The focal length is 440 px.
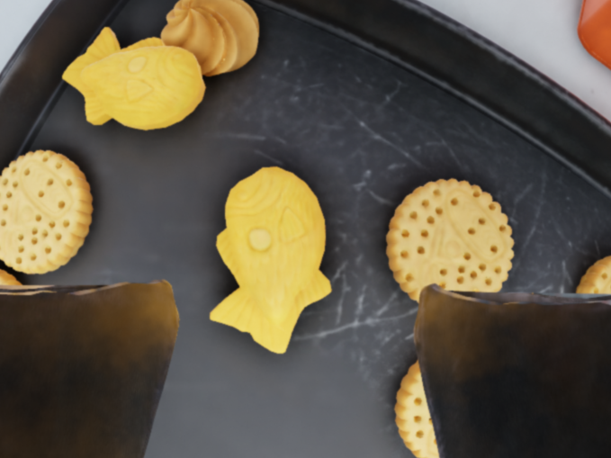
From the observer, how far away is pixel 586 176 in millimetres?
168

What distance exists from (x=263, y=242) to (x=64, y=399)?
0.315 ft

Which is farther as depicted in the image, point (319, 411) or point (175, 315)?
point (319, 411)

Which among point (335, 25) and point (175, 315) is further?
point (335, 25)

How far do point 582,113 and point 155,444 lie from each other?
0.689 ft

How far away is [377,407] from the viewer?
15.2 cm

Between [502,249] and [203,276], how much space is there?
0.359ft

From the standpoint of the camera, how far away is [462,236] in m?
0.150

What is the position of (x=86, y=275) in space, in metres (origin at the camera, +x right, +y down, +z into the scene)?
(-0.084, 0.017, 0.155)

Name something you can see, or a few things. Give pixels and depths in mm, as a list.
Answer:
- round cookie [466,243]: 150 mm
- fish-shaped cookie [287,251]: 139 mm
- swirled cookie [210,31]: 158 mm

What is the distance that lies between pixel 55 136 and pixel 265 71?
0.092 metres

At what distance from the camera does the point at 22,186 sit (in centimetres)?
14.8

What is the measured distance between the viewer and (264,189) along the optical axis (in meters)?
0.141

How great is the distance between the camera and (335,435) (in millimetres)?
150

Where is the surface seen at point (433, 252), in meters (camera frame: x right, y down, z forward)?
(0.044, 0.008, 0.149)

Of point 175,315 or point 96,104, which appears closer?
point 175,315

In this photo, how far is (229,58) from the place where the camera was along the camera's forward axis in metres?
0.162

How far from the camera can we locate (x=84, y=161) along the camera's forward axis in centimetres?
16.2
